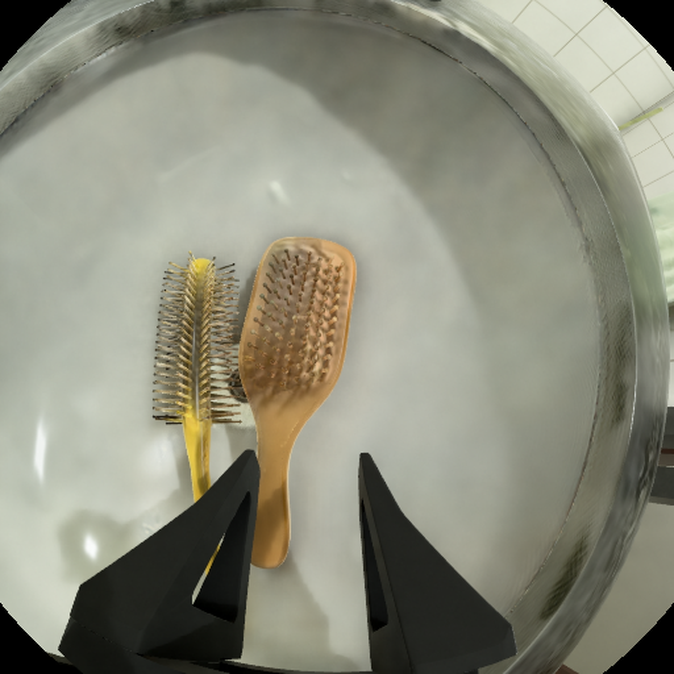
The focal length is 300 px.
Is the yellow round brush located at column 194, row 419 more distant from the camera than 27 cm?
Nope

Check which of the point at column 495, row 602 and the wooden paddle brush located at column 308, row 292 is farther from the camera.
I'd go with the wooden paddle brush located at column 308, row 292.

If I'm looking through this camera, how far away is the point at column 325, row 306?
Somewhere near 15.4 cm.

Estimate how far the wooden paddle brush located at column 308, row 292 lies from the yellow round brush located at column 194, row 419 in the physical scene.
I'd say 8.6 cm.

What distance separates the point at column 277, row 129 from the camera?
Maybe 14.9 cm.

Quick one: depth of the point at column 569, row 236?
About 11.0 cm from the camera.

